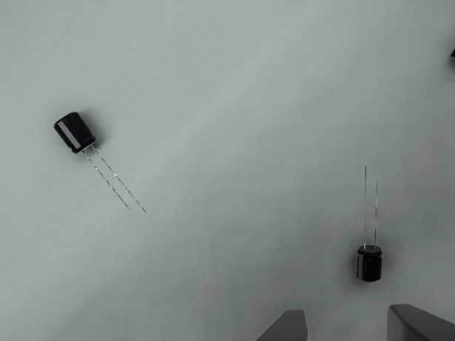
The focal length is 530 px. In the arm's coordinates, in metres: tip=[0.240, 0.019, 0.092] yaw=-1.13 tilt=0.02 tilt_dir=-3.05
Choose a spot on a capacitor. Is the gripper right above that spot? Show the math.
Capacitor: at (372, 255)
Going straight down, the gripper lands at: (331, 276)
Error right in the image ≈ 0.010 m
Error up in the image ≈ 0.007 m
Image right, in the arm's axes = (cos(yaw), sin(yaw)) = (cos(-1.13), sin(-1.13)) = (0.427, -0.904)
Image up, in the arm's axes = (-sin(yaw), cos(yaw)) = (0.904, 0.427)
Move = error right * image right + error up * image up = 0.010 * (0.427, -0.904) + 0.007 * (0.904, 0.427) = (0.011, -0.006) m
Goal = tip + move = (0.240, 0.019) + (0.011, -0.006) = (0.251, 0.013) m
Distance to move = sqrt(0.011^2 + (-0.006)^2) = 0.013 m
Lined up (within 0.02 m)? 0.013 < 0.02, so yes
